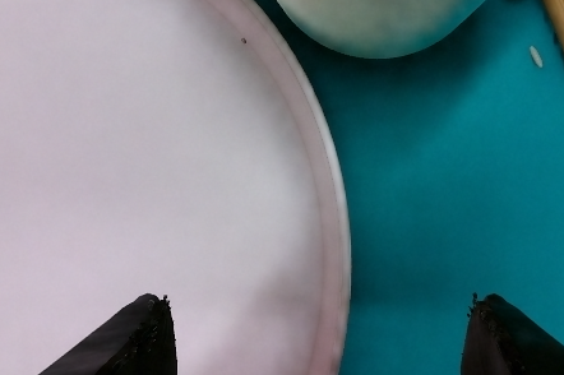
<question>Quick one: fingertip distance to the spot at (64, 117)? Report lengths in metres. Tell me briefly.</question>
<answer>Estimated at 0.113 m.</answer>
